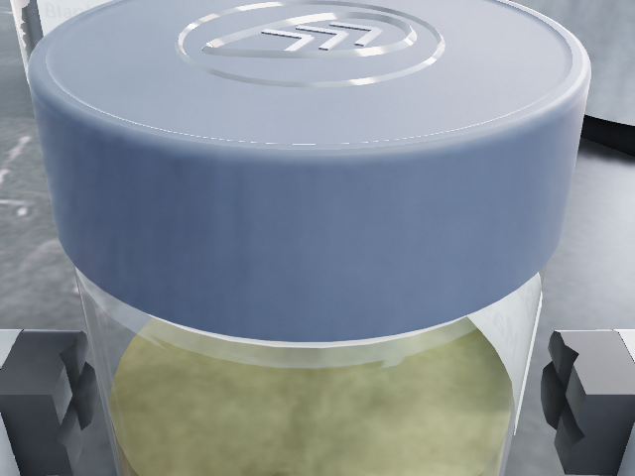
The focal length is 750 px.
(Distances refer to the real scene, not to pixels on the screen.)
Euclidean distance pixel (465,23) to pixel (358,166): 0.056 meters
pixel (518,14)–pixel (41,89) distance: 0.082 meters
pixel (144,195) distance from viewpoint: 0.092 meters
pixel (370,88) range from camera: 0.103 meters
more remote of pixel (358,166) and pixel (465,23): pixel (465,23)
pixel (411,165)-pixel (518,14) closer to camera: pixel (411,165)
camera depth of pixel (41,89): 0.101 meters
